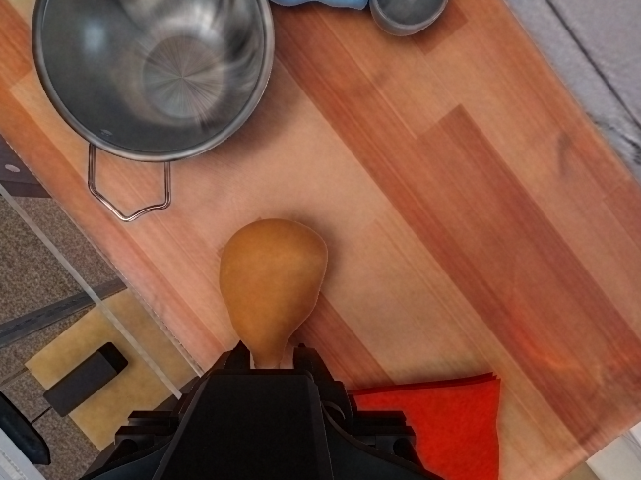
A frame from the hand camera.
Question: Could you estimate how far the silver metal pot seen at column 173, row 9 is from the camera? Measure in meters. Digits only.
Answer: 0.128

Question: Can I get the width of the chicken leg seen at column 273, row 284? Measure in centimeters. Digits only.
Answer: 4.4

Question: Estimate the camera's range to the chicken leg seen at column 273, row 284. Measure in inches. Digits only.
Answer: 4.0

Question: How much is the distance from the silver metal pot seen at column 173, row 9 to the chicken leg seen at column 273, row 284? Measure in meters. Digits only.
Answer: 0.143

